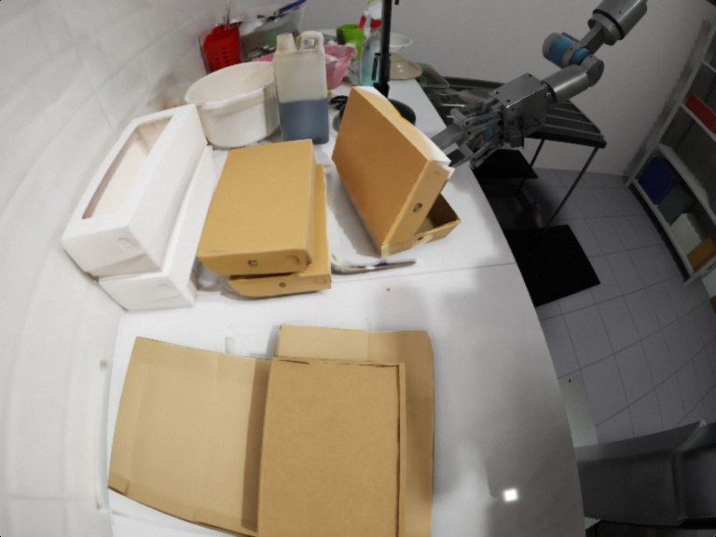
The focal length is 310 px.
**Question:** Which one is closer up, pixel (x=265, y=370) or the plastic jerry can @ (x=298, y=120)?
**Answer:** Pixel (x=265, y=370)

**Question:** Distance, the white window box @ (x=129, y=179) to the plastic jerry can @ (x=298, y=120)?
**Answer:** 307 millimeters

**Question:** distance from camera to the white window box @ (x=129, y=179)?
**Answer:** 369 millimeters

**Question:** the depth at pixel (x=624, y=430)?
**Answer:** 951 millimeters

